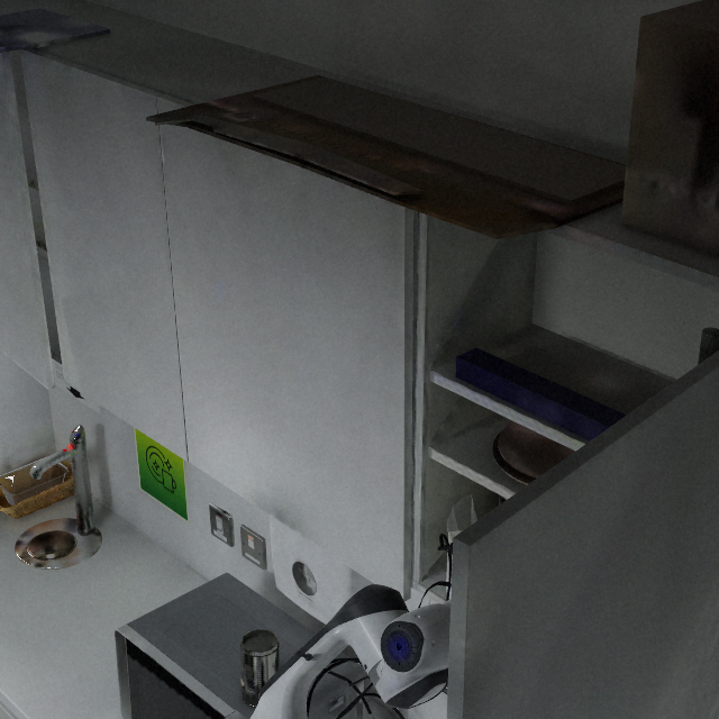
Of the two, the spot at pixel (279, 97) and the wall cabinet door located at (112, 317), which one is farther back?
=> The wall cabinet door located at (112, 317).
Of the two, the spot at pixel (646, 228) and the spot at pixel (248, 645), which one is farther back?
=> The spot at pixel (248, 645).
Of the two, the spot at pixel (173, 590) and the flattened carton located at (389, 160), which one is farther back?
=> The spot at pixel (173, 590).
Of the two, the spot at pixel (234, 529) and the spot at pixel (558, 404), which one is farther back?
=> The spot at pixel (234, 529).
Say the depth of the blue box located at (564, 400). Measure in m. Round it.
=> 1.8 m.
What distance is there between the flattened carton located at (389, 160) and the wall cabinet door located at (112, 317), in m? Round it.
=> 0.9 m.
